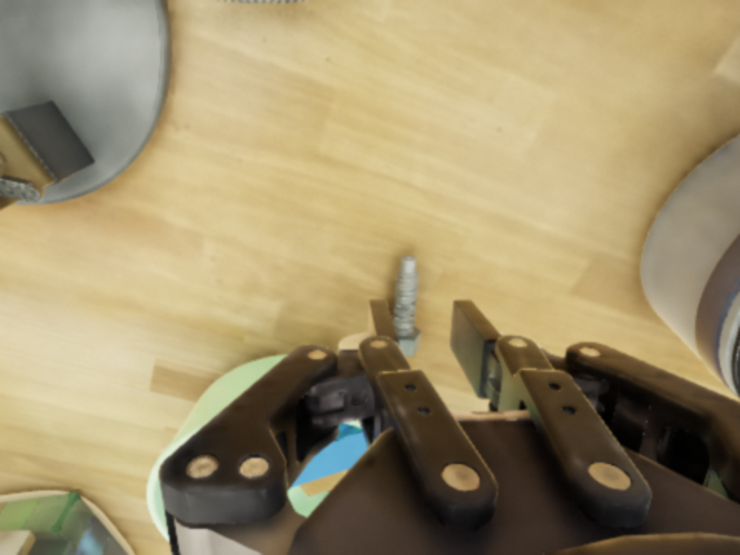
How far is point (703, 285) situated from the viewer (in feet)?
0.587

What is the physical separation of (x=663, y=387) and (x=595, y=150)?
0.120 meters

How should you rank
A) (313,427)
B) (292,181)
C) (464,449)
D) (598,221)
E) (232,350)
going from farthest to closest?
1. (232,350)
2. (598,221)
3. (292,181)
4. (313,427)
5. (464,449)

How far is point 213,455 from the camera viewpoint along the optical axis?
3.18 inches

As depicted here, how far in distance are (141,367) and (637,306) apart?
276 mm

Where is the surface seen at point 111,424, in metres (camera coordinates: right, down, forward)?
(-0.165, 0.094, 0.258)

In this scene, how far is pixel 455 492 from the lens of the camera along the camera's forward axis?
2.76 inches

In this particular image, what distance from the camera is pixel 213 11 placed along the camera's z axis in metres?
0.155

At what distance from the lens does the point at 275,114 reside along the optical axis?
0.573 feet

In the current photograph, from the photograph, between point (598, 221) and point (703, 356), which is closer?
point (703, 356)

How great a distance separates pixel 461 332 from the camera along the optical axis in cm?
16.3

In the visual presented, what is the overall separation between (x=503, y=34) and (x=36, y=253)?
0.759ft

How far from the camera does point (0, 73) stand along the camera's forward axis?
151 mm

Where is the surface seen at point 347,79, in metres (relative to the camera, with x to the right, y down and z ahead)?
(-0.010, -0.079, 0.170)

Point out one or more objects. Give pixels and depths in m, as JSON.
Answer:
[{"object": "grey screw", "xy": [403, 287], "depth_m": 0.209}]

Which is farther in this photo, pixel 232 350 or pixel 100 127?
pixel 232 350

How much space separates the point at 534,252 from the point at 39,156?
0.213 m

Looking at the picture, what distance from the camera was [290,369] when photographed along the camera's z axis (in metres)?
0.112
